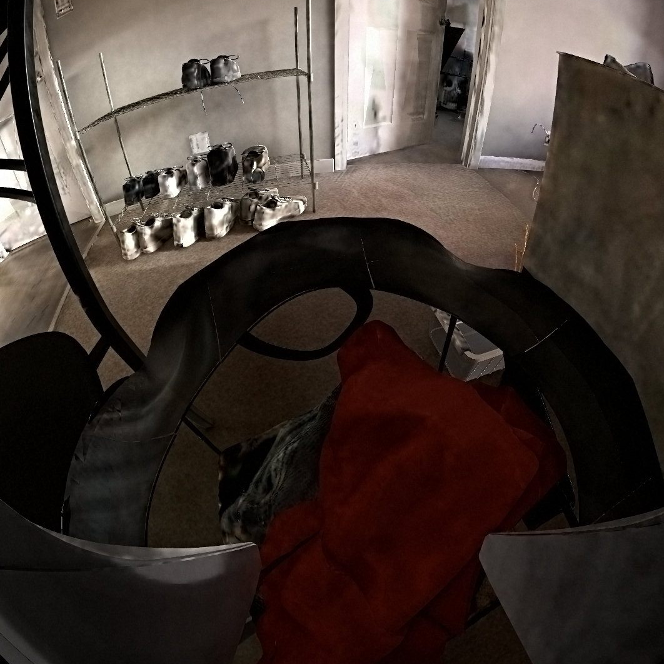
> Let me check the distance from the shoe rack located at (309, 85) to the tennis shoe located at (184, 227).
Measured point to point, the shoe rack located at (309, 85) and the tennis shoe located at (184, 227) are 722mm apart.
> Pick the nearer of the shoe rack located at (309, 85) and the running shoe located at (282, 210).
Between the shoe rack located at (309, 85) and the running shoe located at (282, 210), the lens is nearest to the shoe rack.
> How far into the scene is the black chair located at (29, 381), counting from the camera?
In this image, the depth of the black chair located at (29, 381) is roughly 255mm.
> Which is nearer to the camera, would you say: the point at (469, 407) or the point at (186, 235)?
Looking at the point at (469, 407) and the point at (186, 235), the camera sits closer to the point at (469, 407).
